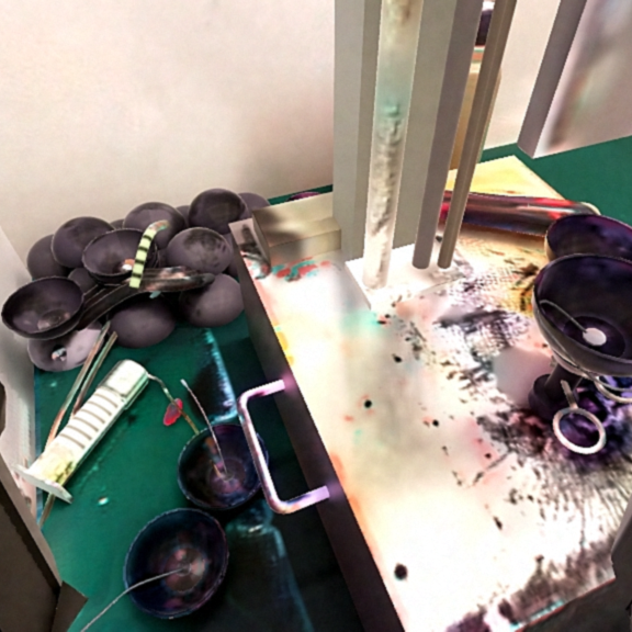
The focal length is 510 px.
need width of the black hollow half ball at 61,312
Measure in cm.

8.0 cm.

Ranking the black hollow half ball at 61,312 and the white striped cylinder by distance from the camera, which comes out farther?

The black hollow half ball.

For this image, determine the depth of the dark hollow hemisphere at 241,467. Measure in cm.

46.3 cm.

